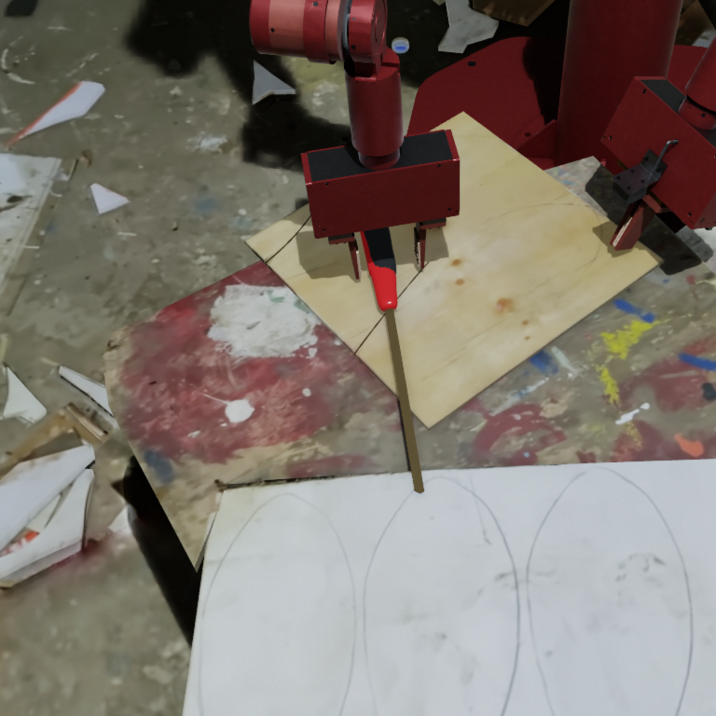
Input: The pale offcut near x=34, y=412 closer than 1 m to the lens? True or false?
Output: False.
Input: Please estimate how far the white tapered shard near x=72, y=100 lies from point x=468, y=179. Reply in plain English.
Output: Straight-line distance, the white tapered shard near x=72, y=100 to point x=468, y=179: 1.113 m.
Input: the depth at the white tapered shard near x=72, y=100? Reply in plain English.
Output: Relative to the camera, the white tapered shard near x=72, y=100 sits at a depth of 1.949 m.
Input: Report the depth value at the light grey offcut near x=461, y=35. Reply in plain English.
Output: The light grey offcut near x=461, y=35 has a depth from the camera of 1.973 m.
